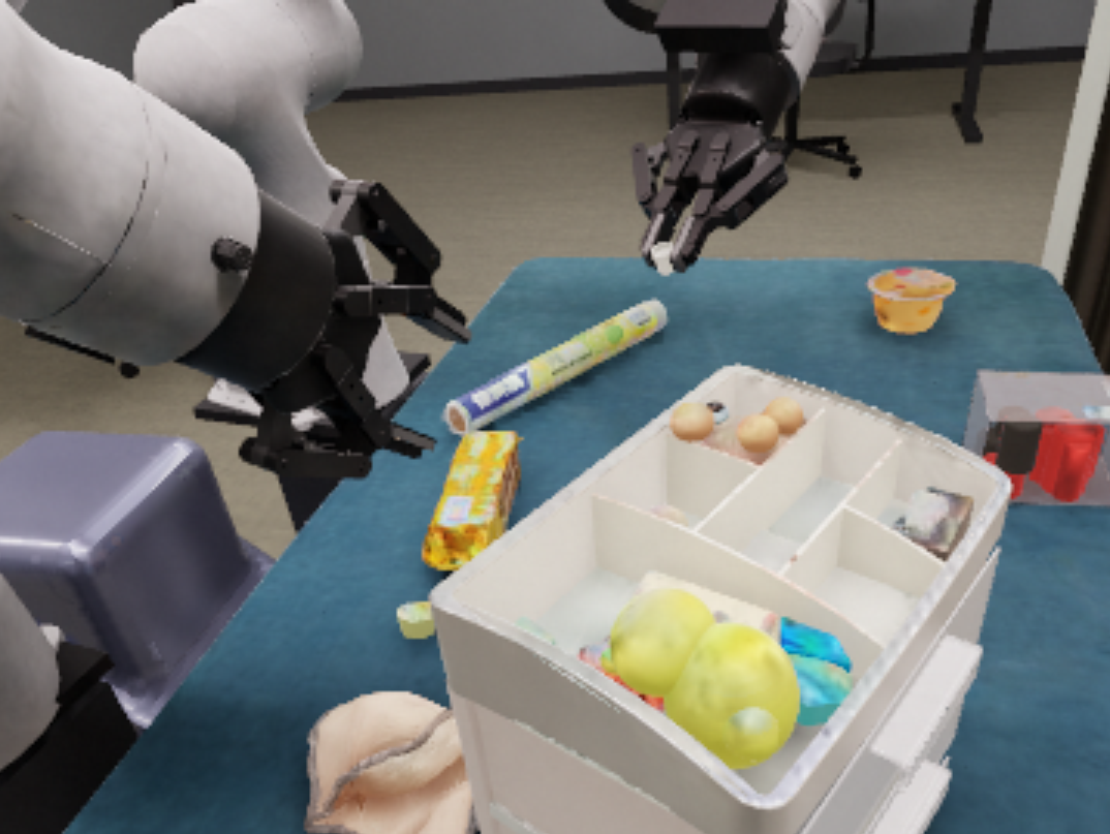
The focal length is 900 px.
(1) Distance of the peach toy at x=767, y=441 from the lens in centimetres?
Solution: about 38.5 centimeters
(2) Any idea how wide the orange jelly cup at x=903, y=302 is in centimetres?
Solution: about 6.9 centimeters
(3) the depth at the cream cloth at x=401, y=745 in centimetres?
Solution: about 54.1 centimeters
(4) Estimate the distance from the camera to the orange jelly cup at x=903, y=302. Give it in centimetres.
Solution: about 96.7 centimeters
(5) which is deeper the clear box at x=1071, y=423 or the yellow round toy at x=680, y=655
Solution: the clear box
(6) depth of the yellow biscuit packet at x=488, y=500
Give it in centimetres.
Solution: about 72.8 centimeters
